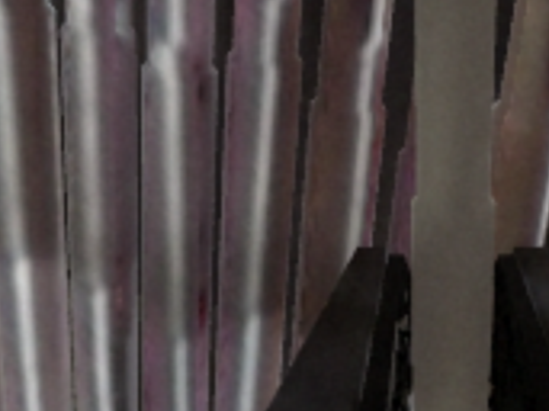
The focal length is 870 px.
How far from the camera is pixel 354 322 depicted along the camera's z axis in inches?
3.08

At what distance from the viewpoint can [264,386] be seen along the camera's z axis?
161mm

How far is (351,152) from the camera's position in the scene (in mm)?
136

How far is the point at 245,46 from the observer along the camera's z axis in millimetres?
137

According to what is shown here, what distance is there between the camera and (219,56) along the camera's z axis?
150 millimetres

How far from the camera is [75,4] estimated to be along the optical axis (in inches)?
5.71

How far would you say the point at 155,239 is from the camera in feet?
0.507

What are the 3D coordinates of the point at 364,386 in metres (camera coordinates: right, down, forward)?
(0.007, 0.014, 0.065)

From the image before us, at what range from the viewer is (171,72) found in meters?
0.143

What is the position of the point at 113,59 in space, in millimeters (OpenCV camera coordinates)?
(-25, -23, 148)

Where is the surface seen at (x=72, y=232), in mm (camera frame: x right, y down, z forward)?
(-34, 5, 161)

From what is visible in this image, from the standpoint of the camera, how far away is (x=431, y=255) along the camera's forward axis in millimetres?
95
